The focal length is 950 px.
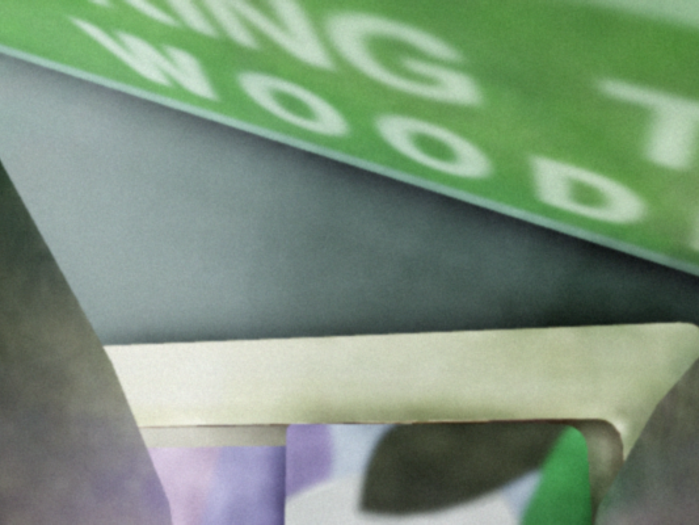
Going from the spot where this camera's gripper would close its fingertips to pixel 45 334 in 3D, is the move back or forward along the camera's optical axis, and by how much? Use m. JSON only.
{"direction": "back", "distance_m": 0.036}

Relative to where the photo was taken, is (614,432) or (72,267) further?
(72,267)

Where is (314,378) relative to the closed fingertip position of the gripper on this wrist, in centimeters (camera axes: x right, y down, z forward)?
(-0.6, -0.8, 1.4)

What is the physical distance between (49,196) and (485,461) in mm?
65

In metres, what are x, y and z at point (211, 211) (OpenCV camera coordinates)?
(-0.017, -0.006, 0.116)

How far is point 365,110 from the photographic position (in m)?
0.09

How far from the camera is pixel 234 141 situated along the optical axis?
0.12 metres

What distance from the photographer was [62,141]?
0.404 feet

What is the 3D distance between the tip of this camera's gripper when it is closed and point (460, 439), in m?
0.01

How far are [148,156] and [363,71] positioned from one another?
4.8 cm

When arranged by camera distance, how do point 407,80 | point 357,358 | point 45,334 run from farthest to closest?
point 357,358
point 407,80
point 45,334

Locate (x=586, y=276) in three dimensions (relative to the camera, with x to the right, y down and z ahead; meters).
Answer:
(0.026, 0.001, 0.103)

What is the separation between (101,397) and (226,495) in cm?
4.2

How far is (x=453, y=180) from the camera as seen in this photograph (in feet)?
0.33

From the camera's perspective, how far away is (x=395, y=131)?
9.2 cm

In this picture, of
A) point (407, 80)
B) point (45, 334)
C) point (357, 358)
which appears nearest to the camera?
point (45, 334)

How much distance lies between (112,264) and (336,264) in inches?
1.13

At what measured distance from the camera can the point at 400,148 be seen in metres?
0.10

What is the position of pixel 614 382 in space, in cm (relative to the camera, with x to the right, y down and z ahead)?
(2.6, 1.2, 9.5)

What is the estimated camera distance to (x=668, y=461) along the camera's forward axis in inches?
2.69

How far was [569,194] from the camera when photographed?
90 mm

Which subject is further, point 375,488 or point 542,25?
point 375,488

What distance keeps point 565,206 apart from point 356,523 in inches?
1.46

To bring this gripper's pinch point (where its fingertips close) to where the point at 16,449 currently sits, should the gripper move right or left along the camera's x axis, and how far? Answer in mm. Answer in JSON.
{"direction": "left", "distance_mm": 19}

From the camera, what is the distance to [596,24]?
0.06m

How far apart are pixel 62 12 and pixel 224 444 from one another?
0.05m

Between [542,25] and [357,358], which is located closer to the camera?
[542,25]
